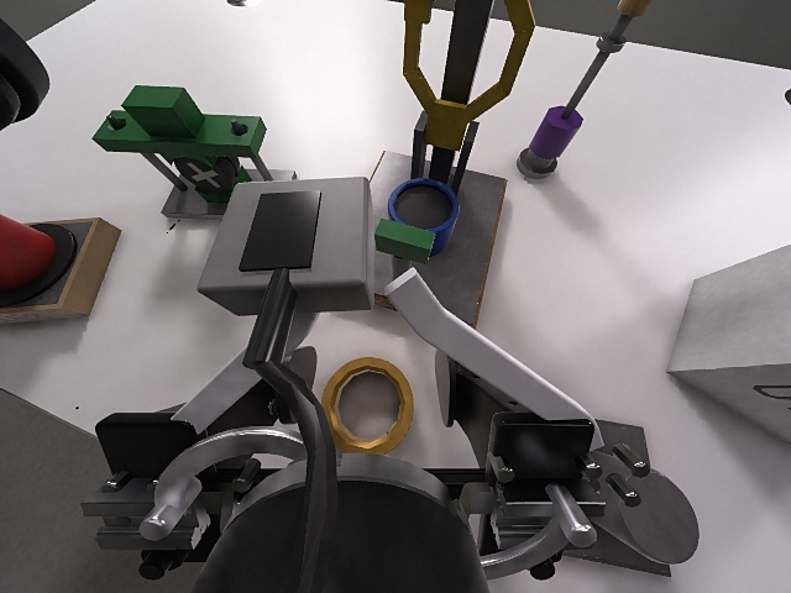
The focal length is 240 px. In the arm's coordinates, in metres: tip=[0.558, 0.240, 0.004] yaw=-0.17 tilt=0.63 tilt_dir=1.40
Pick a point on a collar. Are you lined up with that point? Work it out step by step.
Collar: pixel (354, 366)
Going straight down, the gripper lands at: (376, 360)
Offset right in the picture ≈ -0.019 m
Offset up in the picture ≈ -0.004 m
Picture right, in the arm's axes = (cos(yaw), sin(yaw)) = (cos(-0.17), sin(-0.17)) = (0.986, -0.169)
Picture up, in the arm's axes = (-sin(yaw), cos(yaw)) = (0.169, 0.986)
Move = offset right × picture right + offset up × picture up = -0.019 × (0.986, -0.169) + (-0.004) × (0.169, 0.986) = (-0.019, -0.001) m
New position = tip + move = (0.558, 0.240) + (-0.019, -0.001) = (0.539, 0.239) m
Length of the move = √((-0.019)² + (-0.001)²) = 0.019 m
Lined up (within 0.02 m)? 0.019 < 0.02, so yes
